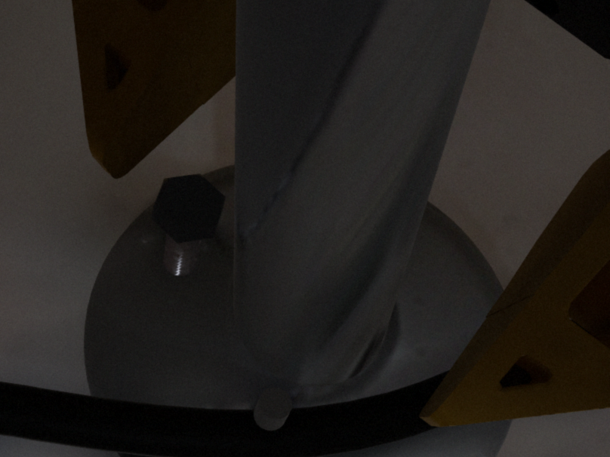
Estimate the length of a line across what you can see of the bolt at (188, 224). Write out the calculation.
Physical size ≈ 1.0 cm
Opposite edges: (152, 212), (215, 233)
Size in the image = √((215 − 152)² + (233 − 212)²) = 66 px
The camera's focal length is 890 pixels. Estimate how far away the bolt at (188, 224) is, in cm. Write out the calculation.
Distance = focal length × physical size ÷ size in the image = 890 × 1.0 ÷ 66 = 13.5 cm
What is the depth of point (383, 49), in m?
0.081
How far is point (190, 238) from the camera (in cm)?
14.0
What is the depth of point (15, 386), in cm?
13.2
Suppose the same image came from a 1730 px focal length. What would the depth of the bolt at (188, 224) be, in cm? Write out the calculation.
Distance = focal length × physical size ÷ size in the image = 1730 × 1.0 ÷ 66 = 26.2 cm
